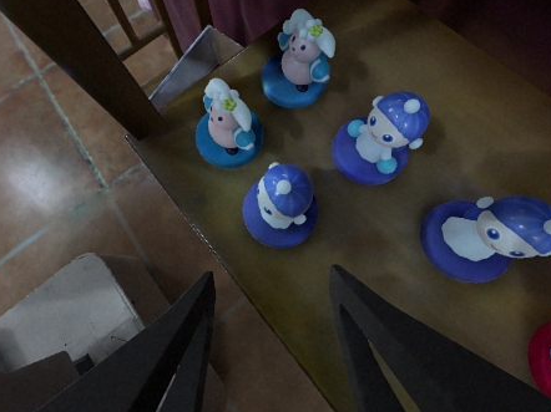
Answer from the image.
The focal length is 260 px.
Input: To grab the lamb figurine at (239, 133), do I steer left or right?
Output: Left
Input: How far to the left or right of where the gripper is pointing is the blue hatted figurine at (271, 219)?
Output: 0.2cm right
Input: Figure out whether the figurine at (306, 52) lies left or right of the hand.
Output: Right
